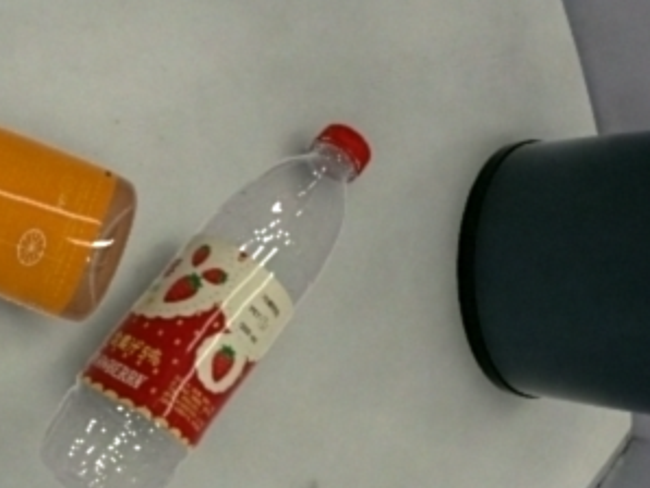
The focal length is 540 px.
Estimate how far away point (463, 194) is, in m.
0.398
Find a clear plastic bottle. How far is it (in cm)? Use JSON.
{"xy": [142, 430], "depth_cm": 20.5}
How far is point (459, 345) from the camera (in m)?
0.406
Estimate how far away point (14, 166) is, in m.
0.170
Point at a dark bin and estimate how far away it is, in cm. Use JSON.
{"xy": [596, 234], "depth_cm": 30.5}
